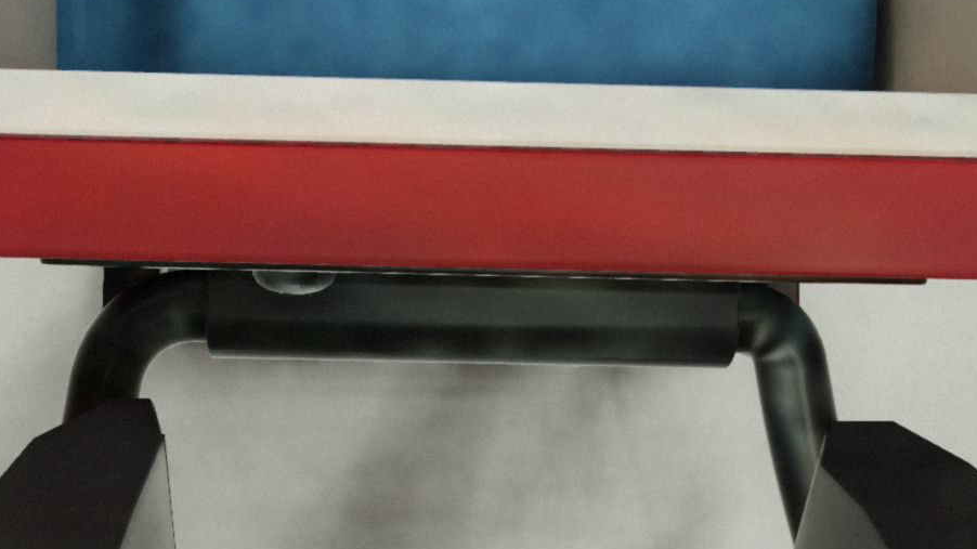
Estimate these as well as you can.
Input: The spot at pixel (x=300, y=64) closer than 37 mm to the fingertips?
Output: No
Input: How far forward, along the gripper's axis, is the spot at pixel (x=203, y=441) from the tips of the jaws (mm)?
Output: ~66 mm
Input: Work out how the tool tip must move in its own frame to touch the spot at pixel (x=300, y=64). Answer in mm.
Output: Left by 19 mm, up by 26 mm, forward by 51 mm
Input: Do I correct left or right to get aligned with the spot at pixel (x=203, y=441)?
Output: Left
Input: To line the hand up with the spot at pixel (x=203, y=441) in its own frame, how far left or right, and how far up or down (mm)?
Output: Left by 37 mm, down by 40 mm
